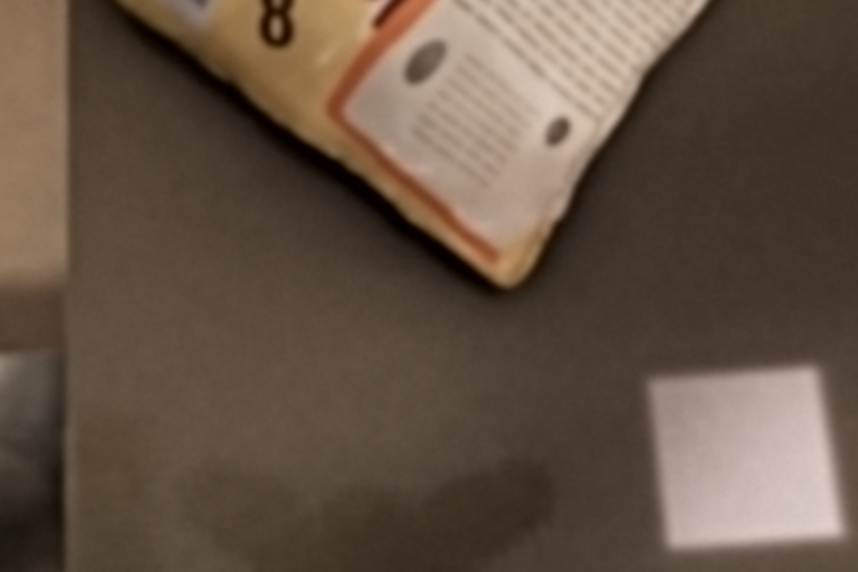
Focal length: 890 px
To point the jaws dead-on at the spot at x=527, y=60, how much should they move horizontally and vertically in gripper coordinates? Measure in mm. Move 43 millimeters to the right and 66 millimeters up.
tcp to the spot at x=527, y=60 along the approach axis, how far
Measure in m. Approx. 0.151 meters.
